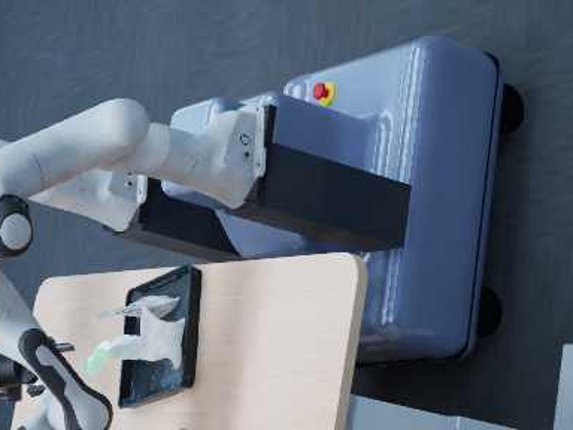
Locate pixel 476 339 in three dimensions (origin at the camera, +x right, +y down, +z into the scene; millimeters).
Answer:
(439, 288, 4195)

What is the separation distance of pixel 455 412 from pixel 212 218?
0.72 meters

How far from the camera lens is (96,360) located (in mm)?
3838

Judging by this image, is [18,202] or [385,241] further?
[385,241]

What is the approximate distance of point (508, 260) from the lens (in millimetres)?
4169

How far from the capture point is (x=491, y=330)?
4.11 metres

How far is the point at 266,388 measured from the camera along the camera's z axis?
11.650 ft

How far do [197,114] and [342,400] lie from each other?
0.93 m

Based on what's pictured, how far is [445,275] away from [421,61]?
0.48 metres

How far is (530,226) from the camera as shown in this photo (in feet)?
13.55

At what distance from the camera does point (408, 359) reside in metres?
4.16

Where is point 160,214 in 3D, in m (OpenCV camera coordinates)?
(-0.291, -0.002, 4.190)

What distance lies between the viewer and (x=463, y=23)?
4.54 meters

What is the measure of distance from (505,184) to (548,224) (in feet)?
0.67

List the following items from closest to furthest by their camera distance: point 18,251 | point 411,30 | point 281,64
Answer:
point 18,251, point 411,30, point 281,64

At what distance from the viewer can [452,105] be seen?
409.6 cm

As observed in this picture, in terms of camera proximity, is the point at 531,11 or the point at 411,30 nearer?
the point at 531,11

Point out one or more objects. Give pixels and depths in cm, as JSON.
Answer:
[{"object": "white food packet", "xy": [149, 303], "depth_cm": 388.3}]
